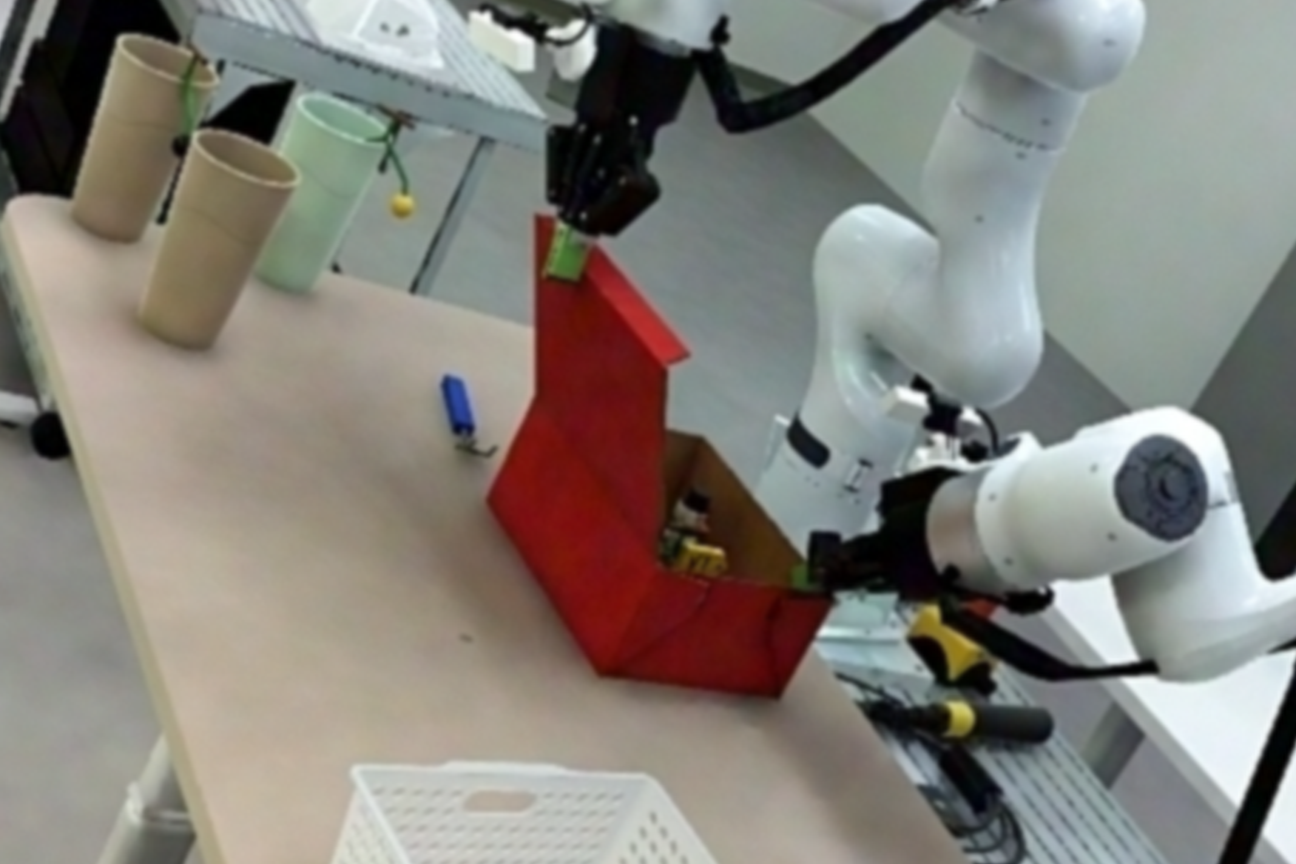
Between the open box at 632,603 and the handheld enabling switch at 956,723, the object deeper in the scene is the handheld enabling switch.
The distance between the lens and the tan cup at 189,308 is 1.61m.
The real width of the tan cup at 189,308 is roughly 0.07m.
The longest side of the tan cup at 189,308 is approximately 0.17m.
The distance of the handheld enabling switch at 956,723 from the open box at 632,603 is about 0.64m.
